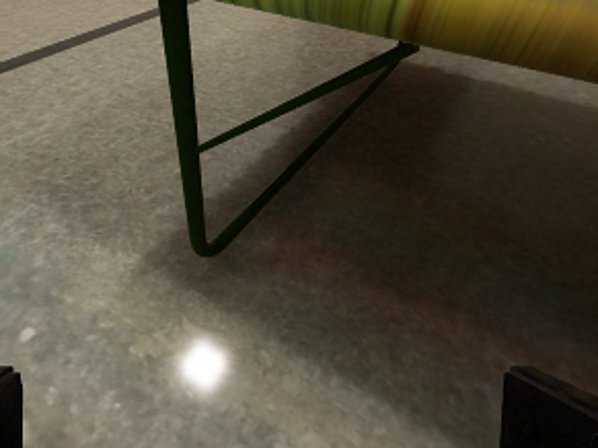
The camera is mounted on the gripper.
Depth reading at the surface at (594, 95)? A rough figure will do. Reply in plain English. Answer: I'd estimate 141 cm.
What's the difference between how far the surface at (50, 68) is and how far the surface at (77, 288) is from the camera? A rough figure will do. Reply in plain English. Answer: Roughly 54 cm.
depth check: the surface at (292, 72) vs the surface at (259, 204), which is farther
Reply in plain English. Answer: The surface at (292, 72), it's more distant.
